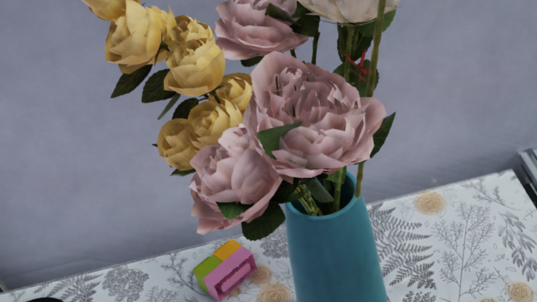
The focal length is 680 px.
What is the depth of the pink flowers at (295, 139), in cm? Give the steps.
Physical span ≈ 11.6 cm
Opposite edges: (236, 225), (340, 75)
Span in pixels = √((340 - 236)² + (225 - 75)²) = 183 px
Distance from the camera = focal length · physical span / span in pixels = 680 · 11.6 / 183 = 43.1 cm
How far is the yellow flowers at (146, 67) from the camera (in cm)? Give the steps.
Physical span ≈ 9.1 cm
Opposite edges: (110, 95), (204, 23)
Span in pixels = √((204 - 110)² + (95 - 23)²) = 118 px
Distance from the camera = focal length · physical span / span in pixels = 680 · 9.1 / 118 = 52.4 cm
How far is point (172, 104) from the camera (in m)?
0.563
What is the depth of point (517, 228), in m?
0.838
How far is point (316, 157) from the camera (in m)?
0.407
